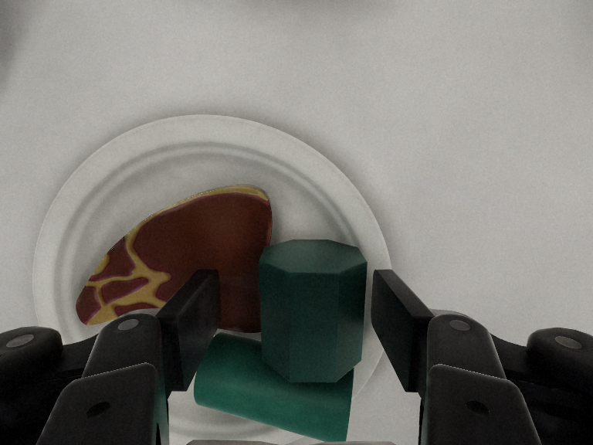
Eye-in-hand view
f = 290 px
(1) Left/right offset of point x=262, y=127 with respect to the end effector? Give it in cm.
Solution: Maybe 1.2 cm to the left.
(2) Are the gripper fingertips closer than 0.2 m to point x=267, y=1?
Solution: yep
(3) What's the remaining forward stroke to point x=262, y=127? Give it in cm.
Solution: Approx. 0.7 cm.
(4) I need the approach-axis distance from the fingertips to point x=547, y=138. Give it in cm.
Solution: I'd say 2.3 cm.
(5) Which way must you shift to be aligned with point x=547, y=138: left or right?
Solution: I'd say right.
